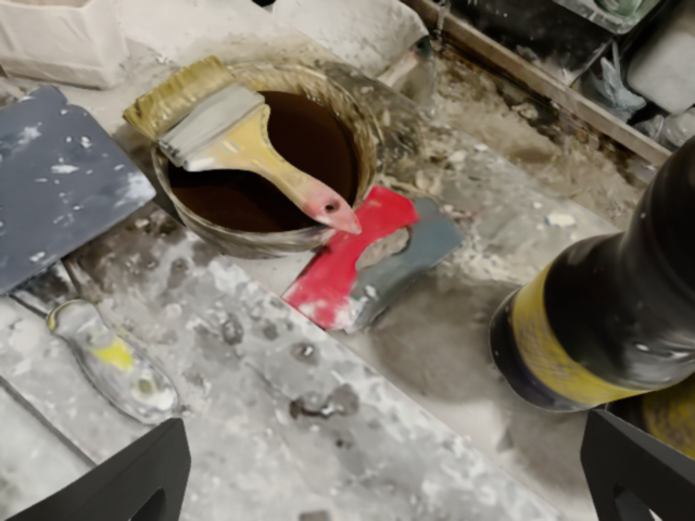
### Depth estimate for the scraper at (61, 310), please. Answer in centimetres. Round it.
35

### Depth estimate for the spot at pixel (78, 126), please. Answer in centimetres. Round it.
40

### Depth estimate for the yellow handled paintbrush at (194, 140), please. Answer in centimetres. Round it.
39

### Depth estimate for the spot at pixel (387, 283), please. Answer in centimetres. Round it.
42

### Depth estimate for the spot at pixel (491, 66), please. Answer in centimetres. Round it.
148

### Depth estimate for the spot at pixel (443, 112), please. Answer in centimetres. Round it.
148

